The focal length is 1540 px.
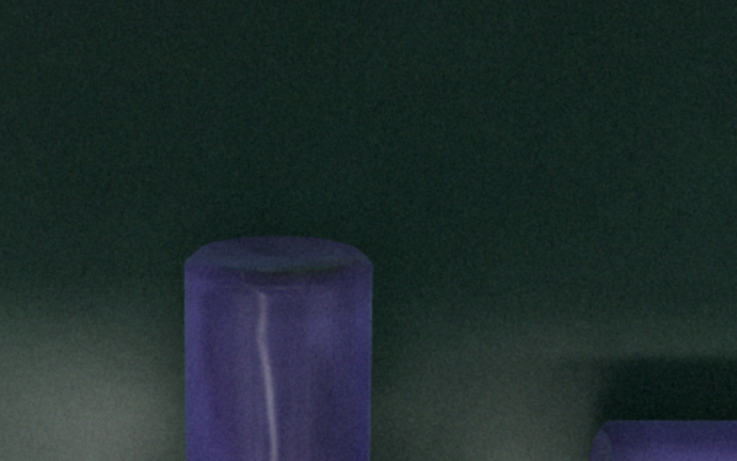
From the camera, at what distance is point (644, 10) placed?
0.568ft

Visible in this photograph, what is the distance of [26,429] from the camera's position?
18.0 cm

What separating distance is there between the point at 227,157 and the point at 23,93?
0.079 feet

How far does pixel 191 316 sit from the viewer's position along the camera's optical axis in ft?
0.476

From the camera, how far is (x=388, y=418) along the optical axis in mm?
182

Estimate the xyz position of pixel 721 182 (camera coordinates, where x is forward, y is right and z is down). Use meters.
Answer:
(0.178, 0.040, -0.006)

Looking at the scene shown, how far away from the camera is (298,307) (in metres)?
0.140

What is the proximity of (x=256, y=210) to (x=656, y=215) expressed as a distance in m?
0.046

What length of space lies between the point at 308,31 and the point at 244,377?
0.154 ft

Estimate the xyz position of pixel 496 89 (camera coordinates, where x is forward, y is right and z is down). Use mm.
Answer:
(174, 14, -16)

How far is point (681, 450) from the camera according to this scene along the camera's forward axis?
17.0 cm

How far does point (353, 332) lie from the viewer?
0.473 ft

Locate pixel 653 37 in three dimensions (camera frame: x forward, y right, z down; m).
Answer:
(0.174, 0.032, -0.022)

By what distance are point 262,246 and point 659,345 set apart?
0.055m

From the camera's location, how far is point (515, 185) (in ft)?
0.580

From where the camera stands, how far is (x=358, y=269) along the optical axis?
0.144 metres
